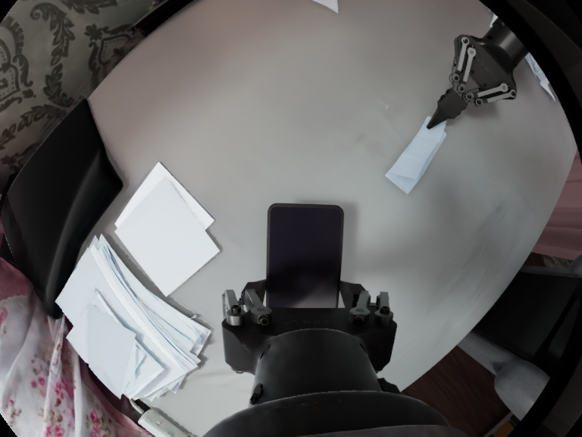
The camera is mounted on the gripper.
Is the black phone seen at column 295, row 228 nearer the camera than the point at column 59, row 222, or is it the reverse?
black phone seen at column 295, row 228
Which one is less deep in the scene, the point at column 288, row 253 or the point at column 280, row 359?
point at column 280, row 359
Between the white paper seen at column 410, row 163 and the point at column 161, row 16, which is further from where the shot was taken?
point at column 161, row 16
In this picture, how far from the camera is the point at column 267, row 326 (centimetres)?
11.3
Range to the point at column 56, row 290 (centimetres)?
24.6
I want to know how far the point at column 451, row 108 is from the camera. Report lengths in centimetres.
21.2
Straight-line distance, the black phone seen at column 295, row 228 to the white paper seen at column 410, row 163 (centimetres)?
14.8
